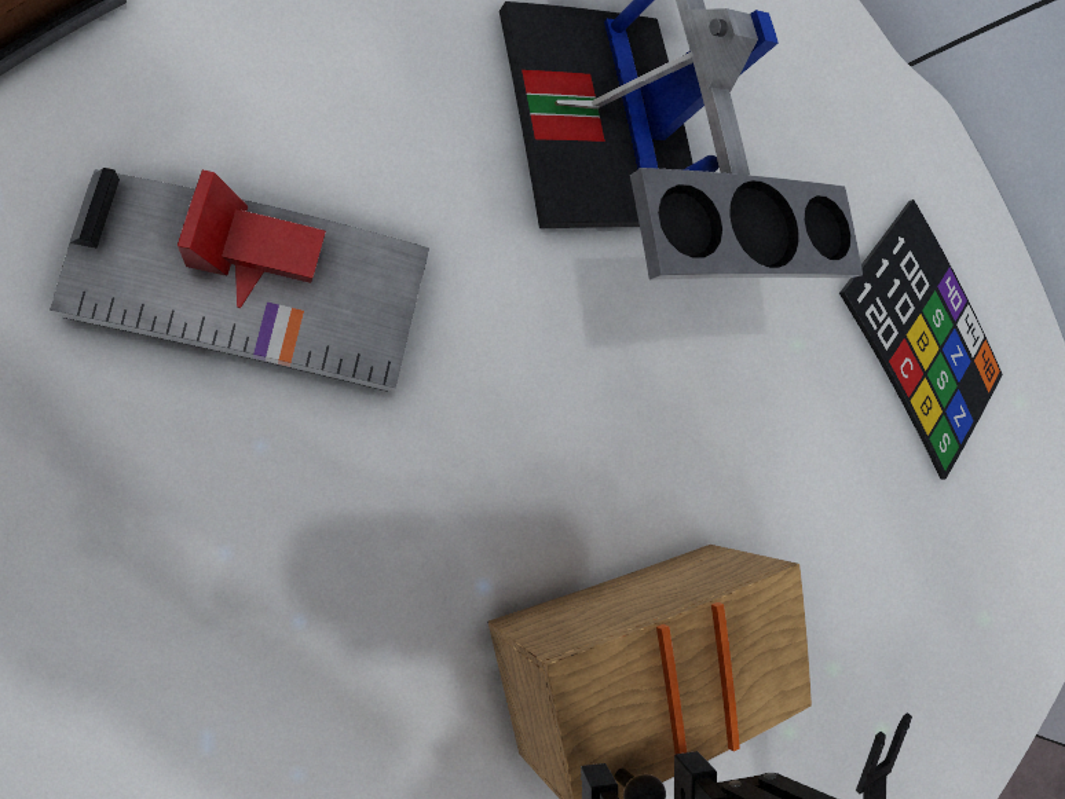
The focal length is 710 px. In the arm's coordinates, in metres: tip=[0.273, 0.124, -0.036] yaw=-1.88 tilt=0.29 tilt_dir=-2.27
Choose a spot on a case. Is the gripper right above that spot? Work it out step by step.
Case: pixel (673, 682)
Going straight down, the gripper lands at: (610, 762)
Error right in the image ≈ 0.021 m
Error up in the image ≈ 0.024 m
Image right, in the arm's axes = (cos(yaw), sin(yaw)) = (cos(-1.88), sin(-1.88)) = (-0.304, -0.953)
Image up, in the arm's axes = (-sin(yaw), cos(yaw)) = (0.953, -0.304)
Move = error right · image right + error up · image up = 0.021 · (-0.304, -0.953) + 0.024 · (0.953, -0.304) = (0.016, -0.027) m
New position = tip + move = (0.273, 0.124) + (0.016, -0.027) = (0.289, 0.097) m
Distance to move = √(0.016² + (-0.027)²) = 0.031 m
Lined up (within 0.02 m)? 0.031 ≥ 0.02, so no
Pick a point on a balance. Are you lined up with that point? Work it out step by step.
Balance: pixel (635, 136)
Going straight down, the gripper lands at: (610, 762)
Error right in the image ≈ 0.048 m
Error up in the image ≈ 0.215 m
Image right, in the arm's axes = (cos(yaw), sin(yaw)) = (cos(-1.88), sin(-1.88)) = (-0.304, -0.953)
Image up, in the arm's axes = (-sin(yaw), cos(yaw)) = (0.953, -0.304)
Move = error right · image right + error up · image up = 0.048 · (-0.304, -0.953) + 0.215 · (0.953, -0.304) = (0.190, -0.111) m
New position = tip + move = (0.273, 0.124) + (0.190, -0.111) = (0.463, 0.013) m
Distance to move = √(0.190² + (-0.111)²) = 0.220 m
Lined up (within 0.02 m)? 0.220 ≥ 0.02, so no
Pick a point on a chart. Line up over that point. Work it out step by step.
Chart: pixel (929, 338)
Going straight down, the gripper lands at: (610, 762)
Error right in the image ≈ 0.228 m
Error up in the image ≈ 0.142 m
Image right, in the arm's axes = (cos(yaw), sin(yaw)) = (cos(-1.88), sin(-1.88)) = (-0.304, -0.953)
Image up, in the arm's axes = (-sin(yaw), cos(yaw)) = (0.953, -0.304)
Move = error right · image right + error up · image up = 0.228 · (-0.304, -0.953) + 0.142 · (0.953, -0.304) = (0.066, -0.260) m
New position = tip + move = (0.273, 0.124) + (0.066, -0.260) = (0.339, -0.136) m
Distance to move = √(0.066² + (-0.260)²) = 0.268 m
Lined up already (within 0.02 m)? 0.268 ≥ 0.02, so no
